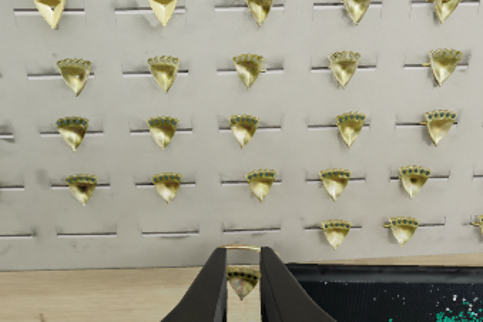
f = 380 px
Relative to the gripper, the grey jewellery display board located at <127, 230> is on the left.
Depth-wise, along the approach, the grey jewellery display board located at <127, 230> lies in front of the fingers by 0.022 meters.
